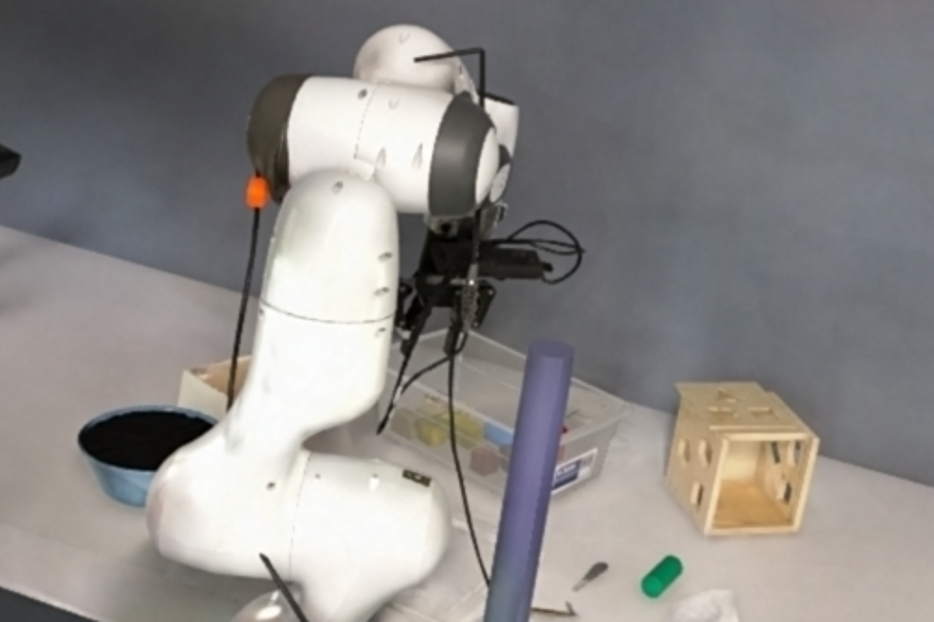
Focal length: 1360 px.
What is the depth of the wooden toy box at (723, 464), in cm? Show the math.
Actual span ~ 21.1 cm
Opposite edges: (667, 467), (815, 461)
Span in the image = sqrt((815 - 667)**2 + (467 - 461)**2) = 148 px
Depth = focal length * actual span / span in the image = 1360 * 21.1 / 148 = 193.9 cm
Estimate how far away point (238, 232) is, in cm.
227.9
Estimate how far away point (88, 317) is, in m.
2.114
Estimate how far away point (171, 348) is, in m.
2.055
